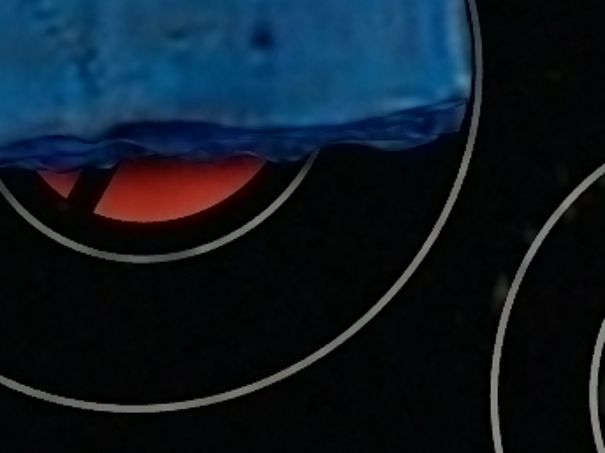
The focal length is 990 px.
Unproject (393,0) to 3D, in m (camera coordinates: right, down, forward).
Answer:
(0.014, -0.035, 0.153)

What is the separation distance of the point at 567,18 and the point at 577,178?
0.027 metres

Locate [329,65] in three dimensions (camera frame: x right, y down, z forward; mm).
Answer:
(4, -25, 153)

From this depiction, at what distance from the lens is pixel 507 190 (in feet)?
0.507

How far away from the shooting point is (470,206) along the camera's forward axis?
0.155m

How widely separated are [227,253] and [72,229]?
0.084 feet

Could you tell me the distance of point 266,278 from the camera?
0.521 ft

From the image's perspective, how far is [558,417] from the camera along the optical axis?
14.9 centimetres

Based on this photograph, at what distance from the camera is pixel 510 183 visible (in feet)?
0.508

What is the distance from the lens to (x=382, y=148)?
0.157m

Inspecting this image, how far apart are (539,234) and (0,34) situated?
0.296 ft

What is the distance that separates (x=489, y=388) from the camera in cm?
15.1

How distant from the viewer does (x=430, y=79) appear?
15.0 centimetres

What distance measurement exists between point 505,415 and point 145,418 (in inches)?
2.22

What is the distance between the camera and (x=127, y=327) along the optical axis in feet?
0.529

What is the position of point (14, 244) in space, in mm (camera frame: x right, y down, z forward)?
(-46, 3, 166)
